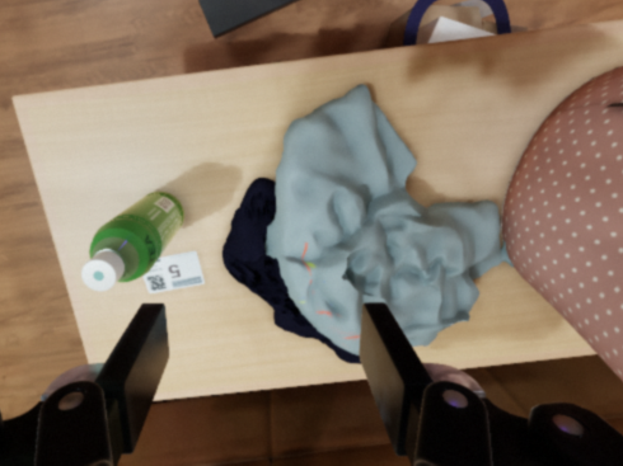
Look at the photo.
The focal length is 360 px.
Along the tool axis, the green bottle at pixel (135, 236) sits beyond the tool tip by 21 centimetres.
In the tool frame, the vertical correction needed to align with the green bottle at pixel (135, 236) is 5 centimetres down.
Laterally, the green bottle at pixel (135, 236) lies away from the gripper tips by 12 centimetres left.
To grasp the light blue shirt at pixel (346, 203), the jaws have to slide right.
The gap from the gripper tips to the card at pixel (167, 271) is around 43 centimetres.
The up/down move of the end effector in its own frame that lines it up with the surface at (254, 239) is 9 centimetres down.
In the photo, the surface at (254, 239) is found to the left of the gripper.
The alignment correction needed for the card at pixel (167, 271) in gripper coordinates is 14 centimetres left and 16 centimetres down.
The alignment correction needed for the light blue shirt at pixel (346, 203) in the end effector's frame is 10 centimetres right and 4 centimetres down.
